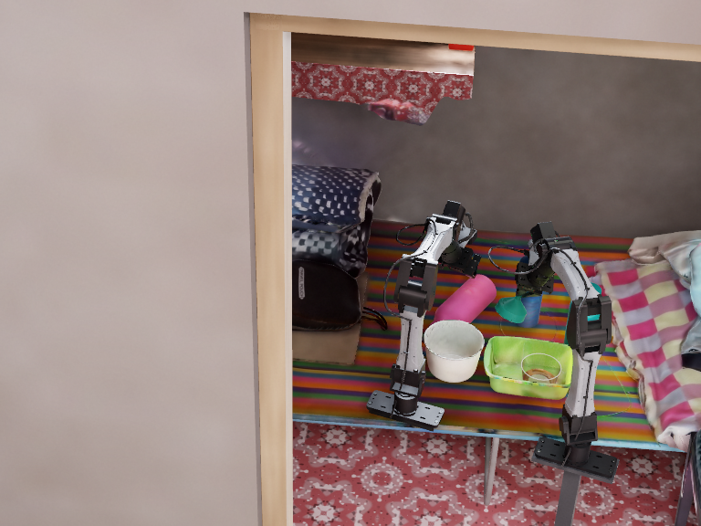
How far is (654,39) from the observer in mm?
1597

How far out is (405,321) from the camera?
3143 mm

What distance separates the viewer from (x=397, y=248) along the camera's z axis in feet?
12.906

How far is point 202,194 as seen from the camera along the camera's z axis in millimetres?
1818

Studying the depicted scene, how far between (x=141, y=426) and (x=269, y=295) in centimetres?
35.2

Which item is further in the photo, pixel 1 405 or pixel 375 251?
pixel 375 251

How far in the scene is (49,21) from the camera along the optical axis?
5.495 ft

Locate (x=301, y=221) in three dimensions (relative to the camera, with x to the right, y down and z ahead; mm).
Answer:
(-143, -121, 3675)

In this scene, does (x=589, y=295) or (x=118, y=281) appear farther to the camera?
(x=589, y=295)

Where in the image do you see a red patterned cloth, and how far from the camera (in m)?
[384, 89], 3.434 m

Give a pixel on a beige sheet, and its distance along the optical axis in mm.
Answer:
[302,346], 3537 mm

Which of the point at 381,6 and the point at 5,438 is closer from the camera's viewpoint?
the point at 381,6

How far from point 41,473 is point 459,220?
148.8 cm

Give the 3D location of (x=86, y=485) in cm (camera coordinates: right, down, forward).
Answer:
(-46.7, 39.3, 222.1)

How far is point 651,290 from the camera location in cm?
370.7

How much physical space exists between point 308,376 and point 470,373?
1.458 ft

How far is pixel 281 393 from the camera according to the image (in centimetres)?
209.1

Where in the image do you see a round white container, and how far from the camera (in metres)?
(445,337), 3.513 metres

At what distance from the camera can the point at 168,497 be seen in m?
2.216

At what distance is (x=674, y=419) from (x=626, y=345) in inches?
13.46
